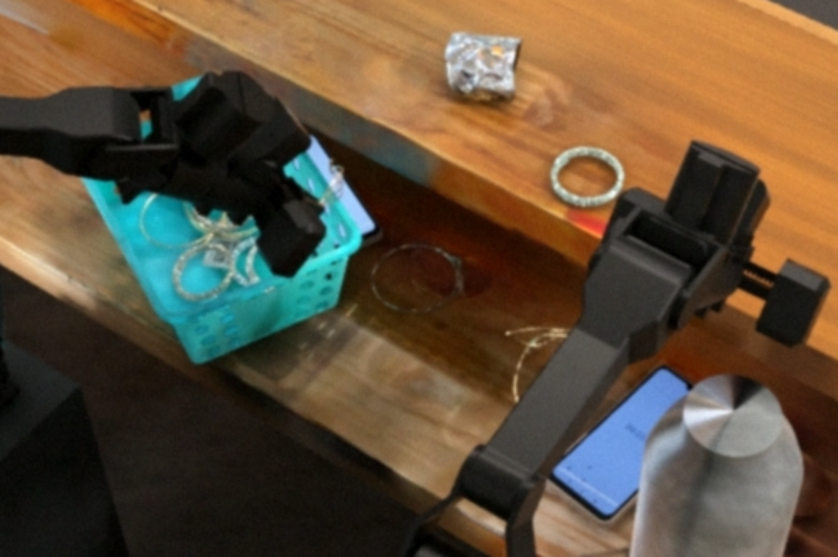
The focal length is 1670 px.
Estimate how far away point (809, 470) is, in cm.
158.8
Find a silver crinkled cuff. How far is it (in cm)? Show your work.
Position in the image: (492, 60)
Opposite edges: (445, 62), (514, 71)
Span in pixels = sqrt((514 - 445)**2 + (71 - 62)**2) = 70 px
True span ~ 6.7 cm
Distance = focal length * true span / span in pixels = 1670 * 6.7 / 70 = 159.8 cm
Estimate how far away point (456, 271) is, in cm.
176.2
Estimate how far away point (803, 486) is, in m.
1.574
